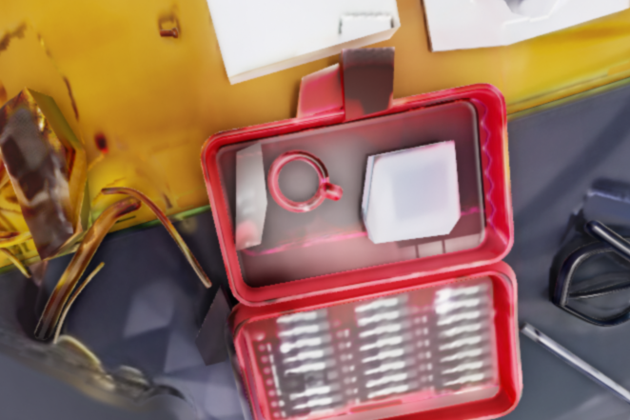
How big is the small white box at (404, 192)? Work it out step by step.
Real size ≈ 5.1 cm
Edges: (362, 198), (458, 186)
Size in the image = √((458 - 362)² + (198 - 186)²) = 97 px
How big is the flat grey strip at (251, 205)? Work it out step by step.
Real size ≈ 5.6 cm
Edges: (251, 145), (251, 246)
Size in the image = 246 - 145 = 101 px
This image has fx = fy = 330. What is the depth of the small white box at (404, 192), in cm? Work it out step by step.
Depth = focal length × real size / size in the image = 330 × 5.1 / 97 = 17.4 cm
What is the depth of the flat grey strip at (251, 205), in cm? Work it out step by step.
Depth = focal length × real size / size in the image = 330 × 5.6 / 101 = 18.3 cm
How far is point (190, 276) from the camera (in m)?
0.205
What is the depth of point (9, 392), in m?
0.217
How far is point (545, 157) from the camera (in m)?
0.197
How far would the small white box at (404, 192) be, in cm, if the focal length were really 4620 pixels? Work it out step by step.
Depth = focal length × real size / size in the image = 4620 × 5.1 / 97 = 242.9 cm
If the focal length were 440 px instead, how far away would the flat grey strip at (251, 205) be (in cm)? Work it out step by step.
Depth = focal length × real size / size in the image = 440 × 5.6 / 101 = 24.4 cm
